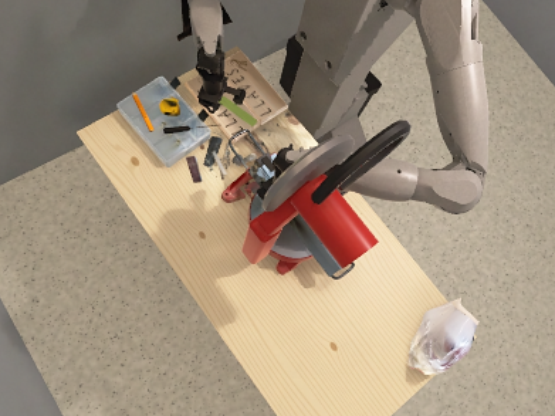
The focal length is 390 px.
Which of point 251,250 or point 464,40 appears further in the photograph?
point 251,250

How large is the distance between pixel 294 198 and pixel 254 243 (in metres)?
0.21

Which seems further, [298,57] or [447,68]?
[298,57]

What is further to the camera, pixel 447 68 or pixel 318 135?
pixel 318 135

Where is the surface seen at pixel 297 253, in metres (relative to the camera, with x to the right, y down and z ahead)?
(0.064, 0.147, 1.256)

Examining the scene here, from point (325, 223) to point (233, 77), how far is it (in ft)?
2.85

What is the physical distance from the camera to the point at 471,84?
37.87 inches

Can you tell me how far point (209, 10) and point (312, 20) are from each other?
11.39 inches

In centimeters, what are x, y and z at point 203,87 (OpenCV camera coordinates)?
(-22.9, -36.9, 125.1)

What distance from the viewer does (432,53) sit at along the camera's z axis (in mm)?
982

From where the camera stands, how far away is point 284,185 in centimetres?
86.8

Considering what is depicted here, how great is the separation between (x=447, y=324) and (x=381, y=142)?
0.73 metres

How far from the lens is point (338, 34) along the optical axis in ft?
3.67

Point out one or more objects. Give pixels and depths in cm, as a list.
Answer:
- clear organizer box (188,117): 141.0 cm
- crumpled plastic bag (430,354): 120.3 cm
- red mitre saw (324,215): 88.7 cm

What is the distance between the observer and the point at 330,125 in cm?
167.2

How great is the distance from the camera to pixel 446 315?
1255 millimetres

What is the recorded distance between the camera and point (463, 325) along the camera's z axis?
1194 mm

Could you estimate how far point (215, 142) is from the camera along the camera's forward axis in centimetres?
143.1
